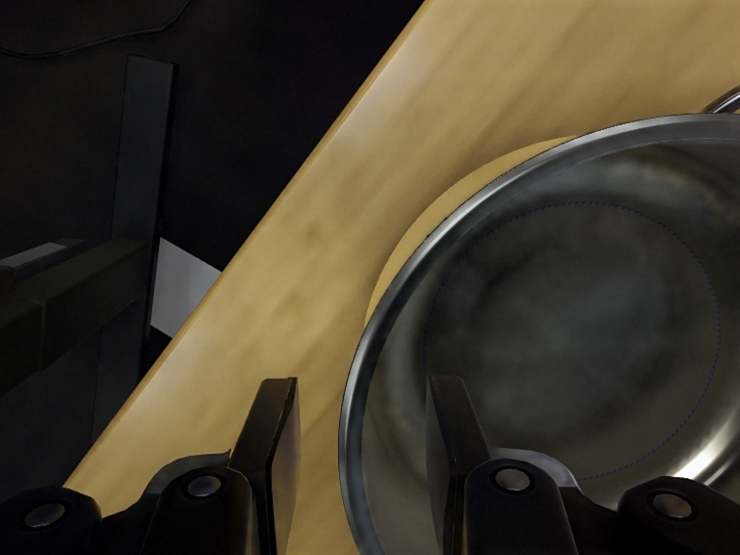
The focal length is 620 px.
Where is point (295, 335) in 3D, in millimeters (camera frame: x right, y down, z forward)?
(-20, 16, 167)

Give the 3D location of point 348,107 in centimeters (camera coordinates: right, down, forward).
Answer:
(-0.5, -4.2, 15.3)

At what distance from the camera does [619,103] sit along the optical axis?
15.3cm

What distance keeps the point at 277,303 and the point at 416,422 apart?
50mm

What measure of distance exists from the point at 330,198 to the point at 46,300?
1.844 feet

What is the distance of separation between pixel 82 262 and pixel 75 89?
335mm

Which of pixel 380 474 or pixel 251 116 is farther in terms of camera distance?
pixel 251 116

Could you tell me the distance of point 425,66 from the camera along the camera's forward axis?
0.150m

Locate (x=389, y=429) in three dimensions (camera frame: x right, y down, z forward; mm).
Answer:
(5, 41, 167)

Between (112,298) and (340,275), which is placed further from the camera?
(112,298)

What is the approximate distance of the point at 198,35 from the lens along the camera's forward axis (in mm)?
921

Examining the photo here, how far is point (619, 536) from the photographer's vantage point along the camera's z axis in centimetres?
7.8

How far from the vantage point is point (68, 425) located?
3.513 ft

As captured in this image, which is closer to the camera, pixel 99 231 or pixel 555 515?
pixel 555 515

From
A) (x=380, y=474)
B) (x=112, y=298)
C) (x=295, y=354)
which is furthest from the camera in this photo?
(x=112, y=298)

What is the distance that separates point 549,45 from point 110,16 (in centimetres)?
93.4

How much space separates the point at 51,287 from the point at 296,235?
590mm

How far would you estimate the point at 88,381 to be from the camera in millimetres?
1051

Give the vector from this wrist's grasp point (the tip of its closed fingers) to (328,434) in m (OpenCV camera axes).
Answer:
(-0.010, 0.015, 0.046)

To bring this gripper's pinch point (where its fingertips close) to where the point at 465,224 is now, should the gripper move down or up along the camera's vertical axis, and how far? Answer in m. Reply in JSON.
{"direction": "up", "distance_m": 0.038}

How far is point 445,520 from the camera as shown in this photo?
0.302 ft

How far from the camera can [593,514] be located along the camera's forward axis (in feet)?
0.271

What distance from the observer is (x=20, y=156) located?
95.8 cm

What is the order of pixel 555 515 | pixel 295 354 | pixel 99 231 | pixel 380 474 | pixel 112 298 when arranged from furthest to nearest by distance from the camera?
pixel 99 231
pixel 112 298
pixel 295 354
pixel 380 474
pixel 555 515

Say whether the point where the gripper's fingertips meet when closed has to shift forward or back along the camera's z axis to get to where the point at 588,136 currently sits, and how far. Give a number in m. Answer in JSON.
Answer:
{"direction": "back", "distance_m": 0.028}

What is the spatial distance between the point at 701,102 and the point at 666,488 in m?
0.112

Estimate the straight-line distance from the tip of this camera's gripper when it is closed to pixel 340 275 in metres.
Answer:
0.046
